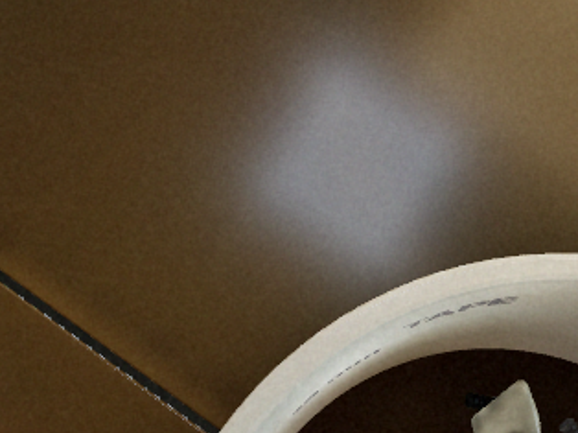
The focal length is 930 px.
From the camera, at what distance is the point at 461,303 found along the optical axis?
0.325 feet

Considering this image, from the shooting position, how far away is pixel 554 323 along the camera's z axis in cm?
11.6

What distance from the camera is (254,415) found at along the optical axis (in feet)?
0.303

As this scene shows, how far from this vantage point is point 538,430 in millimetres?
107

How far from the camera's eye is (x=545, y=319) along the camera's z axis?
115mm

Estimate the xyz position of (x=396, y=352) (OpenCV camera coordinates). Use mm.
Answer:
(15, 18, 124)

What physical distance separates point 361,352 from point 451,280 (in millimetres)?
17

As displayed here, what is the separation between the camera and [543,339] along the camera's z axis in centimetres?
12.9

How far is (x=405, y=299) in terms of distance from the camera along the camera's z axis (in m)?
0.094

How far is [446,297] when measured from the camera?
0.309 ft

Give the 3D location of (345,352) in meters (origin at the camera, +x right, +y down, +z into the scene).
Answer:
(0.006, 0.014, 0.096)

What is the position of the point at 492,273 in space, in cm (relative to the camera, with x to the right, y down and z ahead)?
(2.1, 0.6, 9.4)

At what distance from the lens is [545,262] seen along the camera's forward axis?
3.70 inches
